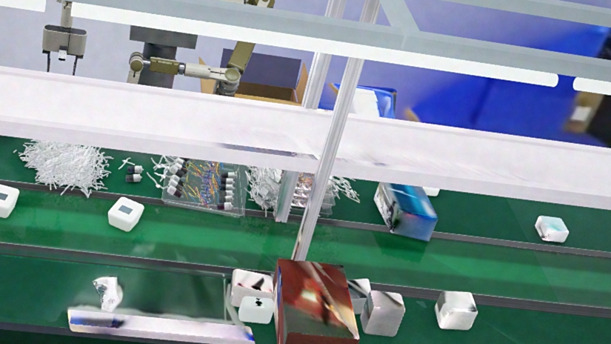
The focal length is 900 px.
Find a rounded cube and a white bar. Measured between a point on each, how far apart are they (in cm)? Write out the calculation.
Rounded cube: pixel (381, 308), depth ≈ 284.9 cm
White bar: pixel (198, 335), depth ≈ 272.2 cm
Offset in the image plane ≈ 57.5 cm
Depth offset = 284.9 - 272.2 = 12.7 cm
Distance = √(offset in the image plane² + depth offset²) = √(57.5² + 12.7²) = 58.9 cm
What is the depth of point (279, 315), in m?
2.805
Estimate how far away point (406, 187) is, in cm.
347.8
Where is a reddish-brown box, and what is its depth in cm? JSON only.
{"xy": [324, 334], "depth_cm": 268.2}
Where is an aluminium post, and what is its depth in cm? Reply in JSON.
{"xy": [318, 73], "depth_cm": 298.2}
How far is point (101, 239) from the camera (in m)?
3.045
